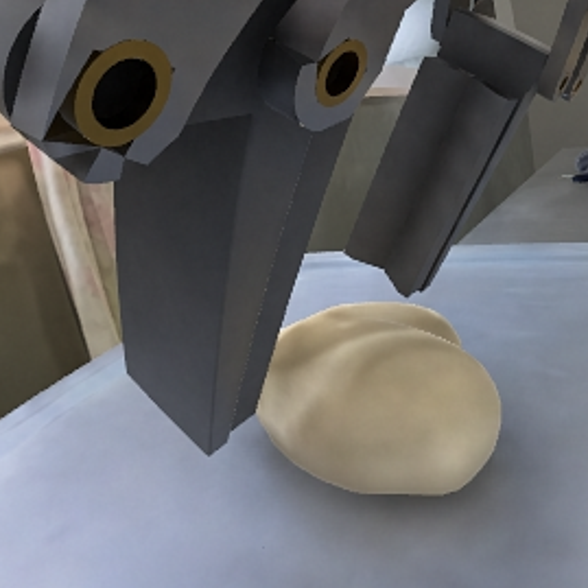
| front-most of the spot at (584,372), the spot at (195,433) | the spot at (195,433) |
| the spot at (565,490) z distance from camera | 74mm |
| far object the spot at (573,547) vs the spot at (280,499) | the spot at (280,499) |
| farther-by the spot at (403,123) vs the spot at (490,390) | 24mm |
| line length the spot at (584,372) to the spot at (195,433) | 89mm |
